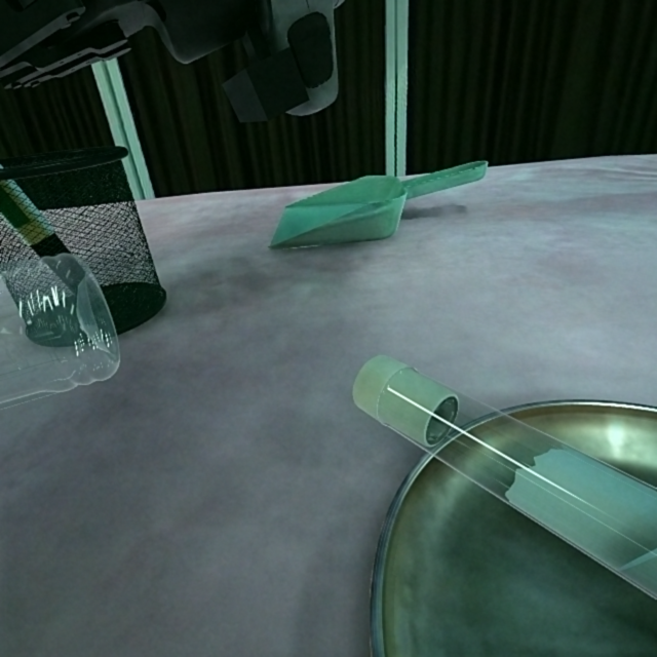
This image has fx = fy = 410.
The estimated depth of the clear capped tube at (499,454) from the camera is 10.0 cm.
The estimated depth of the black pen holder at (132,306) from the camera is 26.6 cm.
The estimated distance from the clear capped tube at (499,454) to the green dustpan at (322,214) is 36.6 cm.
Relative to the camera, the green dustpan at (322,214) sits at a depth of 43.0 cm.
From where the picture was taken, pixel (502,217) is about 37.3 cm away.
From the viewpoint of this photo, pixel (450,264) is 28.8 cm away.
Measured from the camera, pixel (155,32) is 70.1 cm away.
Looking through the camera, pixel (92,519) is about 13.2 cm away.
